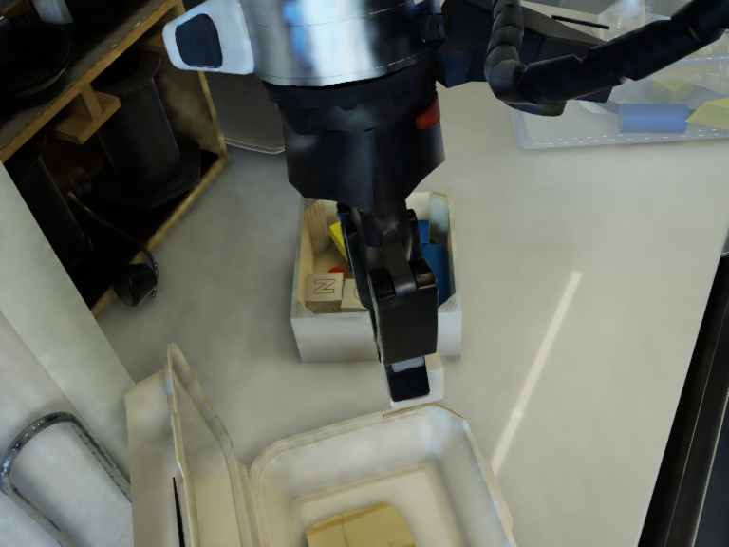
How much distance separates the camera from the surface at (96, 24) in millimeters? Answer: roughly 579 mm
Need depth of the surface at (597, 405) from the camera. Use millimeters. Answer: roughly 560 mm
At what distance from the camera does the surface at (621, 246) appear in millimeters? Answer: roughly 654 mm
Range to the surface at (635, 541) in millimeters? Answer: roughly 496 mm
